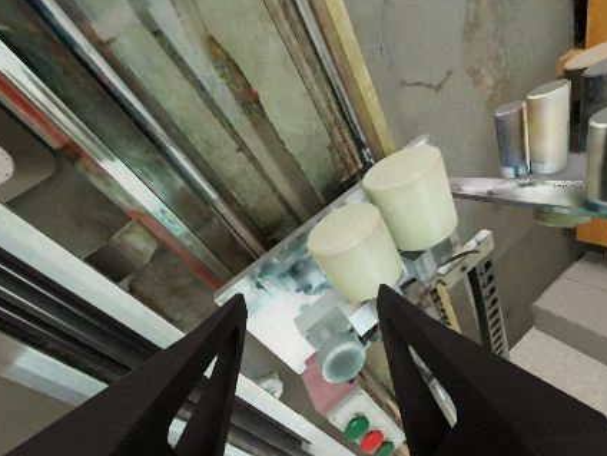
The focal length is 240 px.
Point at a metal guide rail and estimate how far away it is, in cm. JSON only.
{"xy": [138, 109], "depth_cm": 26.1}
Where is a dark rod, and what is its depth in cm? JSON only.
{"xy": [26, 298], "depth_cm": 22.4}
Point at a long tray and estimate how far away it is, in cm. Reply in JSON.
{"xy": [25, 237], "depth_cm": 18.1}
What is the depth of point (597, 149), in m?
0.17
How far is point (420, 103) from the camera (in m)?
1.23
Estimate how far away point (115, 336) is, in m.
0.28
